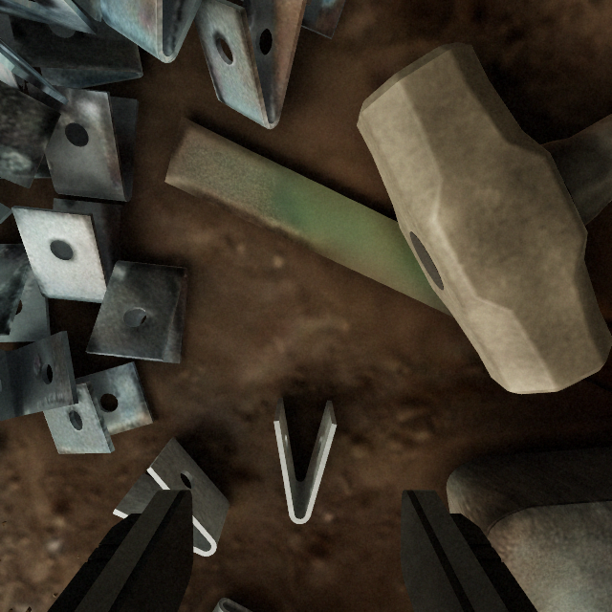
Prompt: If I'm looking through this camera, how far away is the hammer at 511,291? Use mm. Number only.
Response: 134

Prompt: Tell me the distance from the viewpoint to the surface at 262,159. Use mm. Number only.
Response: 173

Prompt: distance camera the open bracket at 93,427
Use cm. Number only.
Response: 16.3

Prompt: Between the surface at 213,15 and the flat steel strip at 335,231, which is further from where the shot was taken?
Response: flat steel strip at 335,231

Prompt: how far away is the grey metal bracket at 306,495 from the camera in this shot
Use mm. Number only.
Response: 173

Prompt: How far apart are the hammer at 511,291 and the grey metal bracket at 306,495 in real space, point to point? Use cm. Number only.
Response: 11.3

